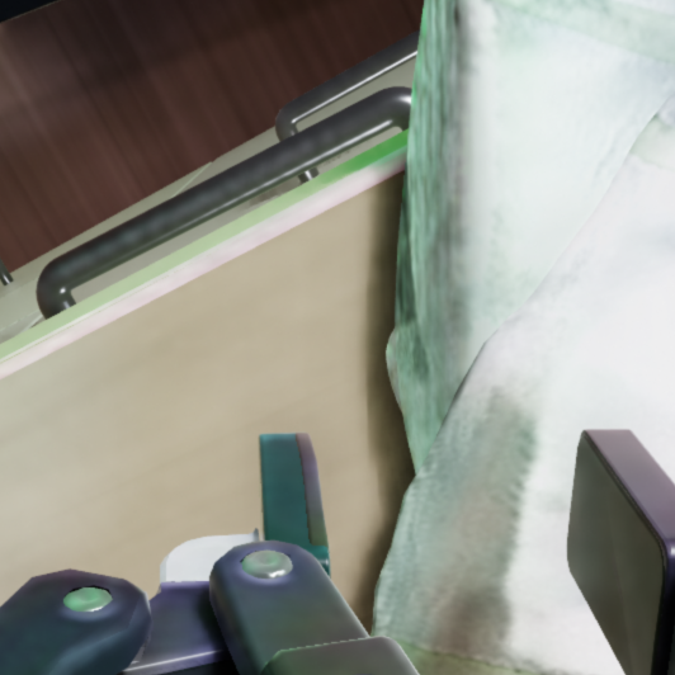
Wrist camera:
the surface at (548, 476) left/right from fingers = Right: 2.0 cm.
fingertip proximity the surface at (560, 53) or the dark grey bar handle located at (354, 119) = The surface at (560, 53).
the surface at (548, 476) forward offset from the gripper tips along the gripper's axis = 1.5 cm.
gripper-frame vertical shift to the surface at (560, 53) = Up: 5.7 cm.
